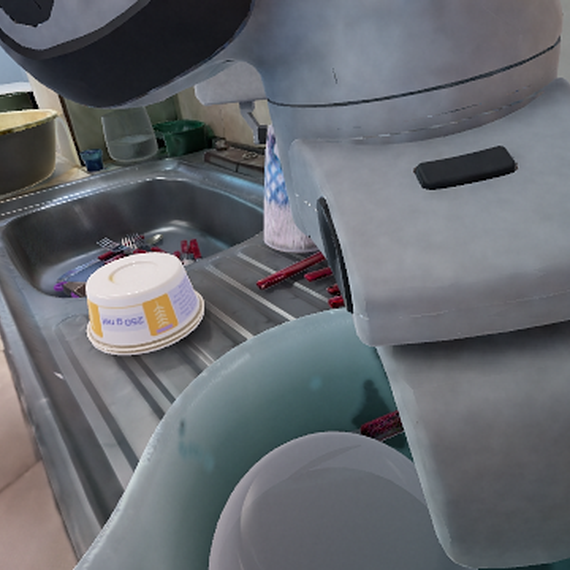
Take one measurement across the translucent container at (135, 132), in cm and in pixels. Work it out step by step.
True span ≈ 9.9 cm
Opposite edges: (106, 140), (153, 128)
Span in the image = √((153 - 106)² + (140 - 128)²) = 49 px
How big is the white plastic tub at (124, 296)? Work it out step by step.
True span ≈ 10.5 cm
Opposite edges: (88, 305), (203, 301)
Span in the image = √((203 - 88)² + (305 - 301)²) = 115 px
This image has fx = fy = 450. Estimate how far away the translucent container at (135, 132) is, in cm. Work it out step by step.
Depth = focal length · true span / span in the image = 450 · 9.9 / 49 = 90.9 cm
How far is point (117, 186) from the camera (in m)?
0.88
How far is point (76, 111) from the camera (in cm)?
92.7
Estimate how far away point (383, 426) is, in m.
0.24
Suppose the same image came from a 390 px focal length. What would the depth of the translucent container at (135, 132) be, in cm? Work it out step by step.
Depth = focal length · true span / span in the image = 390 · 9.9 / 49 = 78.8 cm
